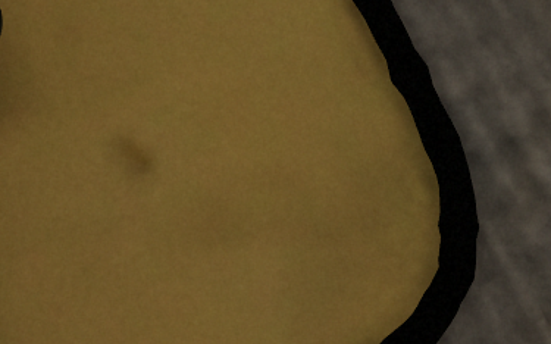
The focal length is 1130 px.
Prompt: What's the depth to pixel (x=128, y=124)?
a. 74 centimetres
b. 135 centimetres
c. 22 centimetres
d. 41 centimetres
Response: c

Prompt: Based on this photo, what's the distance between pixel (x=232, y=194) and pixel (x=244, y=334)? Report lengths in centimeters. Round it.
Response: 3 centimetres

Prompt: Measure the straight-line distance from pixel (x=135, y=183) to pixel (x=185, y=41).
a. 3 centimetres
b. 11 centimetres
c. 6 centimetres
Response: a

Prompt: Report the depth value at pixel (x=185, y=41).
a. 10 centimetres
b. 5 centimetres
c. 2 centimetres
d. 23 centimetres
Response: d

